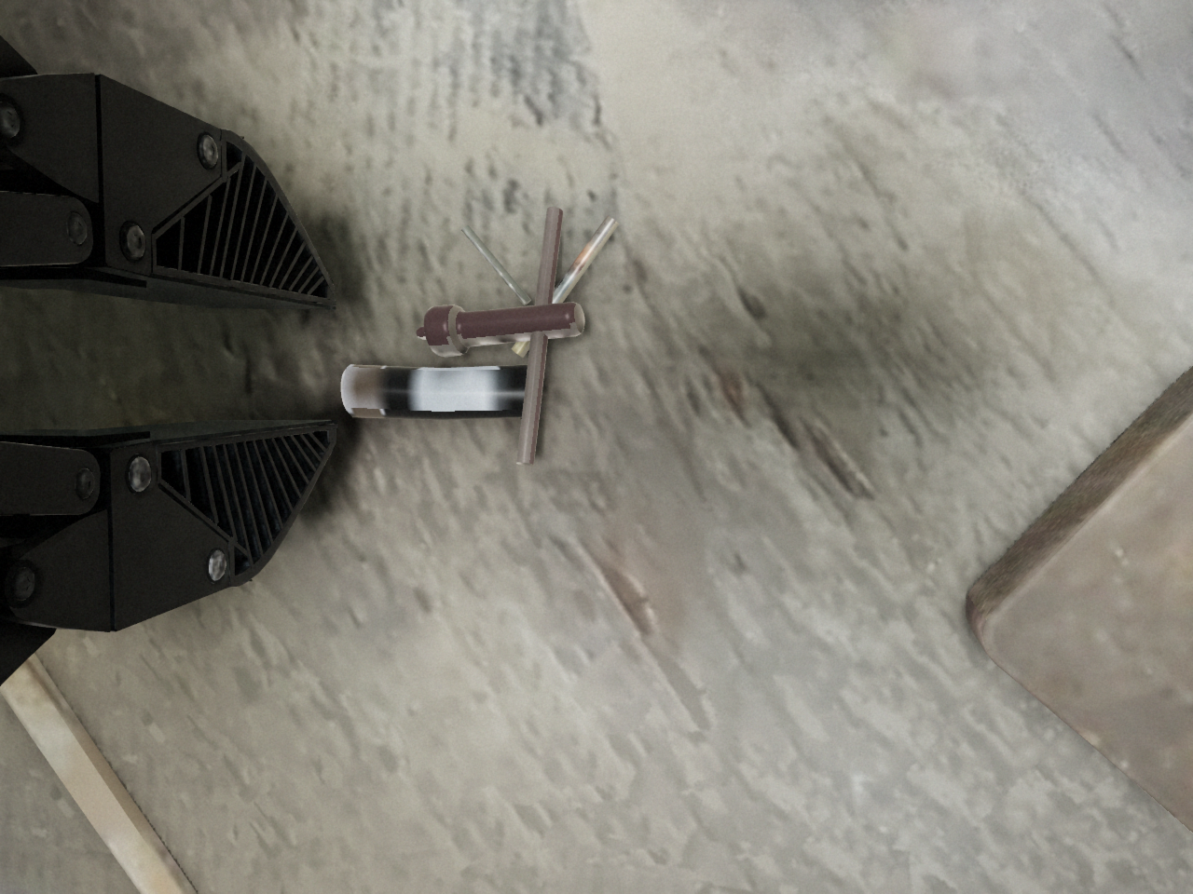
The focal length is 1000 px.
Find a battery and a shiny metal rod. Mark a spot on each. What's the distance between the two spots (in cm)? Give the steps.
Battery: at (386, 383), depth ≈ 20.9 cm
Shiny metal rod: at (576, 271), depth ≈ 20.9 cm
Difference across the image ≈ 4.6 cm
Depth difference = 20.9 − 20.9 = 0.0 cm
Total distance = √(difference across the image² + depth difference²) = √(4.6² + 0.0²) = 4.6 cm
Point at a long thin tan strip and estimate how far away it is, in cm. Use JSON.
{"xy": [151, 868], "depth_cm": 23.3}
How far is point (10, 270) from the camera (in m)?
0.13
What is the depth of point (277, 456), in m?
0.17
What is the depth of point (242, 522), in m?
0.16
